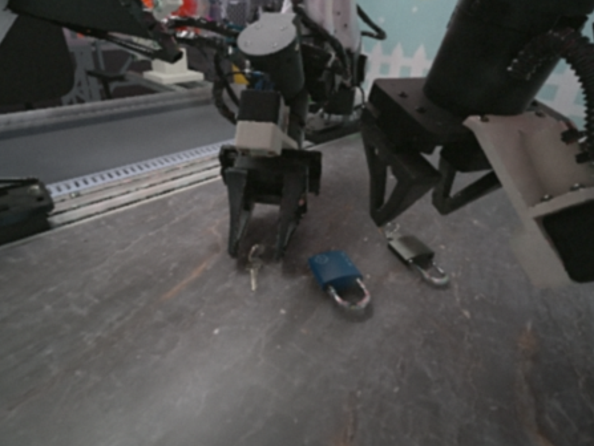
Input: Measure how far the black padlock near 411,246 and the blue padlock near 324,266 are from each other. Reply in plain English.
Output: Taking depth into account, the black padlock near 411,246 and the blue padlock near 324,266 are 9.3 cm apart.
Input: Looking at this photo, is the blue padlock near 324,266 or point 492,23 farther from where the picture was taken? Reply in plain English.
Output: Between the blue padlock near 324,266 and point 492,23, the greater distance from the camera belongs to the blue padlock near 324,266.
Input: Tell which is farther away: the black padlock near 411,246 or point 537,183. Reply in plain English.
Output: For the black padlock near 411,246 versus point 537,183, the deeper object is the black padlock near 411,246.
Input: is point 419,247 nearer to camera compared to point 168,412
Output: no
Input: Can you see whether point 95,211 or point 39,290 is farther from the camera? Reply in plain English.
Output: Comparing how far point 95,211 and point 39,290 are from the camera, the farther is point 95,211.
Input: Please report the distance between the lens and point 71,20. Reply in plain English.
Output: The camera is separated from point 71,20 by 18.7 cm.
